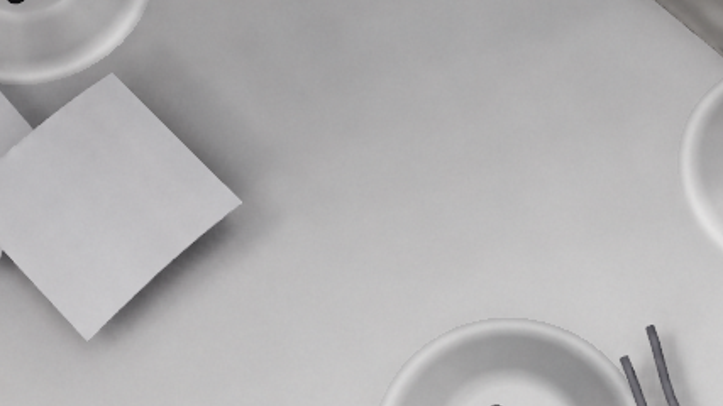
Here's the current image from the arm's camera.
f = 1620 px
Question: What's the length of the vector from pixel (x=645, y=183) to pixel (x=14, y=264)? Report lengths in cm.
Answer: About 9.9 cm.

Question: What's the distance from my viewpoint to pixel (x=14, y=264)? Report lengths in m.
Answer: About 0.252 m.

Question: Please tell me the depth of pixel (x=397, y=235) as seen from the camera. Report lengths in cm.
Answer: About 25.1 cm.

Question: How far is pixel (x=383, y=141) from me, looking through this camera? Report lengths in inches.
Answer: About 10.1 in.

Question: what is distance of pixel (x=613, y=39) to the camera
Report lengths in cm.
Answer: About 26.3 cm.

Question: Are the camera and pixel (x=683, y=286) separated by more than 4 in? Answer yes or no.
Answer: Yes.

